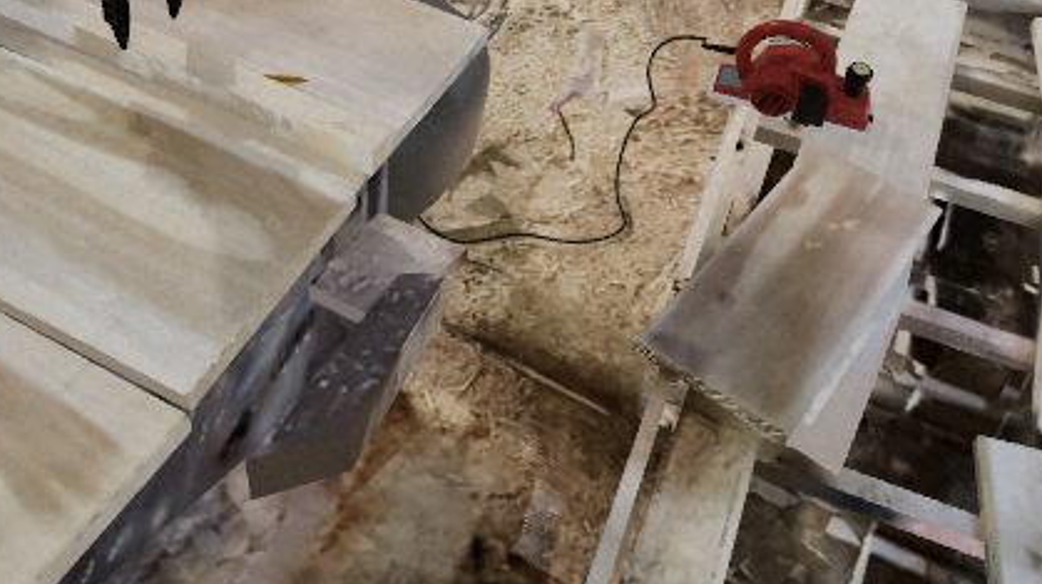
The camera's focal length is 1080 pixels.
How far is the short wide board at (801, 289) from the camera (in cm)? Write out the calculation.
Real size ~ 22.4 cm
Edges: (727, 238), (861, 330)
Size in pixels = sqrt((861 - 727)**2 + (330 - 238)**2) = 163 px
Distance = focal length * real size / size in pixels = 1080 * 22.4 / 163 = 148.4 cm
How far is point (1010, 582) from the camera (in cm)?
129.3
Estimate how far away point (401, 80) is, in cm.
108.1
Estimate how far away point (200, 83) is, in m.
1.012
